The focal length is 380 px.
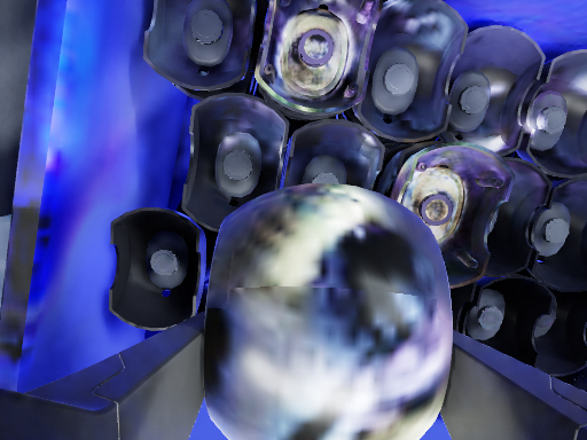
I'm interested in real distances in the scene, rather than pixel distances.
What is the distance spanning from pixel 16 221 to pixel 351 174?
19.8 centimetres

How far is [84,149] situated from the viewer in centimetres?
20.2

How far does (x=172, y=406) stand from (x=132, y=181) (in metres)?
0.222

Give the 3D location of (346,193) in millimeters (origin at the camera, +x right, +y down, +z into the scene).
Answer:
(13, -7, 95)

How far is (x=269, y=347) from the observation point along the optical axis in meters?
0.078

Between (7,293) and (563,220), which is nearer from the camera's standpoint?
(7,293)

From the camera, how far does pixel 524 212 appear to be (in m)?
0.285

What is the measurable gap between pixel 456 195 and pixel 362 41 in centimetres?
11.1

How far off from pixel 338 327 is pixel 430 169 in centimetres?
19.1

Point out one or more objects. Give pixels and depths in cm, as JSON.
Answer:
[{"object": "black loudspeaker half shell", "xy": [228, 124], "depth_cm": 25.5}, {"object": "black speaker half shell", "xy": [308, 316], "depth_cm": 7.7}]

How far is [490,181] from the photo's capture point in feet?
0.724

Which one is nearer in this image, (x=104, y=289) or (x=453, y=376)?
(x=453, y=376)

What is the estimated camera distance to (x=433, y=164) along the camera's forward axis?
0.240 metres

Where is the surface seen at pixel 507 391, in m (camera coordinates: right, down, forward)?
(0.040, 0.032, 0.071)

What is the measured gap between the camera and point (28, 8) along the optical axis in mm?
220

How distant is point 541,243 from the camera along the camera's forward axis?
30.1 cm

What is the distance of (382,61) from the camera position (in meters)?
0.254

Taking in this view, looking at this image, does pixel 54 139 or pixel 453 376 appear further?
pixel 54 139
